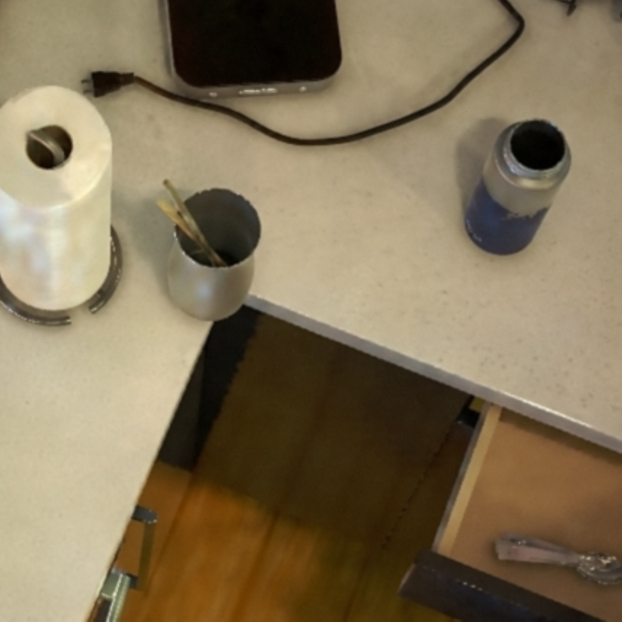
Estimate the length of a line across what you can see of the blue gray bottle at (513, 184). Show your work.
Real size ≈ 7.4 cm
Endpoints: (482, 169), (552, 203)
Size in pixels = √((552 − 482)² + (203 − 169)²) = 78 px
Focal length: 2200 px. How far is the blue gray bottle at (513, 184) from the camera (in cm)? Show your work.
Depth = focal length × real size ÷ size in pixels = 2200 × 7.4 ÷ 78 = 208.7 cm
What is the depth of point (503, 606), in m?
2.161
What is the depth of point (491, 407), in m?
2.241
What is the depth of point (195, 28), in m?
2.282
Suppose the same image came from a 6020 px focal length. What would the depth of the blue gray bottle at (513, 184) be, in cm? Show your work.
Depth = focal length × real size ÷ size in pixels = 6020 × 7.4 ÷ 78 = 571.1 cm
